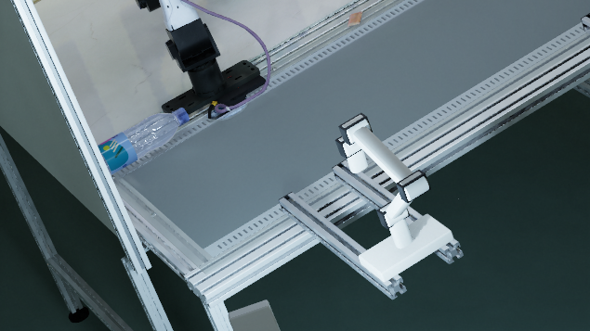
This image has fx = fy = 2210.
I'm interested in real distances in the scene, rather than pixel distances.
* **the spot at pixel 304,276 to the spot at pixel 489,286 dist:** 48 cm
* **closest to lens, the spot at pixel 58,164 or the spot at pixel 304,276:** The spot at pixel 58,164
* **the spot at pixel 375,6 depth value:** 449 cm
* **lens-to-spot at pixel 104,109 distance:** 450 cm
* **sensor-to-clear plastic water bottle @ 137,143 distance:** 425 cm
